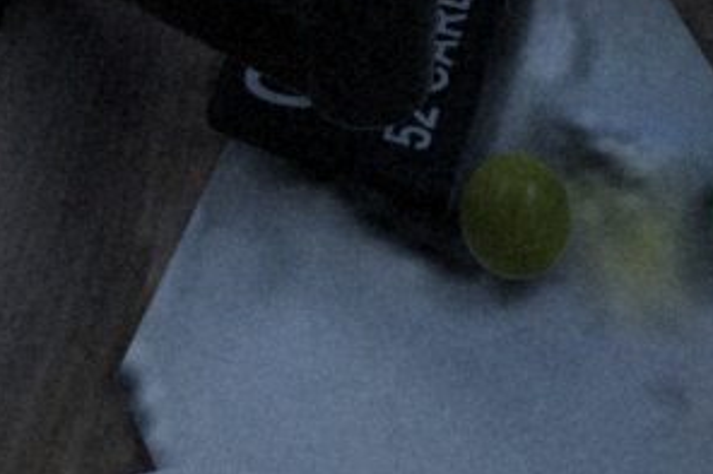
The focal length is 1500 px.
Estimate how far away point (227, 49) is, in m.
0.551
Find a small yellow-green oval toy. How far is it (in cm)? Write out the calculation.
Position in the image: (533, 224)
Edges: (516, 154), (516, 279)
Size in pixels = 279 - 154 = 125 px
Actual size ≈ 4.8 cm
Distance from the camera = focal length * actual size / size in pixels = 1500 * 4.8 / 125 = 57.6 cm
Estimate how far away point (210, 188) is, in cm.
63.3
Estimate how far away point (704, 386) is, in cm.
57.4
